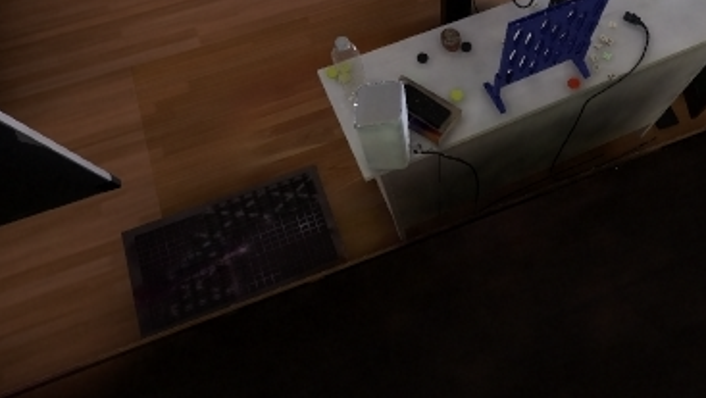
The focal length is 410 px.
Give the depth of the white router at (376, 139) relative to the camera. I need it in cm. Answer in a sentence.
Answer: The white router at (376, 139) sits 89.6 cm from the camera.
Estimate the real-world distance between the clear plastic bottle at (353, 72) and the white router at (376, 139). I need it in cm. Answer in a sentence.
Answer: From the clear plastic bottle at (353, 72) to the white router at (376, 139) it is 19.8 cm.
Need to know the nearer one: point (624, 216) or the black remote at (422, 102). Answer in a sentence.
Answer: Between point (624, 216) and the black remote at (422, 102), the lens is nearest to the black remote at (422, 102).
Is point (701, 368) more remote from the camera than the clear plastic bottle at (353, 72)? Yes or no?
Answer: yes
